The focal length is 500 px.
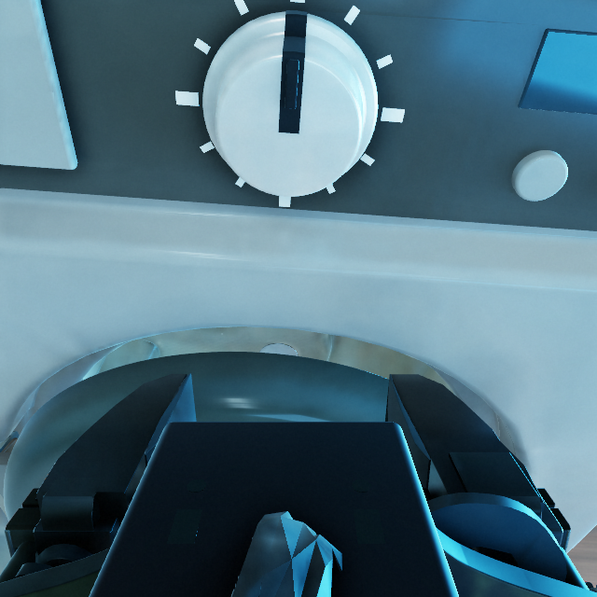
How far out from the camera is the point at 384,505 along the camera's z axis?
45mm

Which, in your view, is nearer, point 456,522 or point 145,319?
point 456,522

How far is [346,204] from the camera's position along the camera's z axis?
0.17 meters

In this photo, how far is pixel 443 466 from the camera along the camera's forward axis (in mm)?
91

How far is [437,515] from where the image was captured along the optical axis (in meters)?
0.07

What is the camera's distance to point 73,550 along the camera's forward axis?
0.08 m

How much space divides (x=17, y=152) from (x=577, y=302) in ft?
0.63

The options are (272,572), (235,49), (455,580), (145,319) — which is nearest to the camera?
(272,572)

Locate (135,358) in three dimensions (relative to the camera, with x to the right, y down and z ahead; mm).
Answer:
(-110, 41, 339)

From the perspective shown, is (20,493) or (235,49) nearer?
(235,49)

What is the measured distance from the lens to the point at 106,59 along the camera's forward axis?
139mm

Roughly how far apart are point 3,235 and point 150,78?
2.85 inches

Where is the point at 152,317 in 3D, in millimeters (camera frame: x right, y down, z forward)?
(-53, 7, 183)

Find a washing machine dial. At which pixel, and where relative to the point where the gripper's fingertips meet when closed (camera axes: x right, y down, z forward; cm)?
(292, 94), offset (0.0, -8.1, -0.8)

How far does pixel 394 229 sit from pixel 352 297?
28 millimetres

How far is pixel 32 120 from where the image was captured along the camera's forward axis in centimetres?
14.7

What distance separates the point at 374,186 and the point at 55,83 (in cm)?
9.9

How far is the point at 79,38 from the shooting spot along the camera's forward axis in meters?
0.14
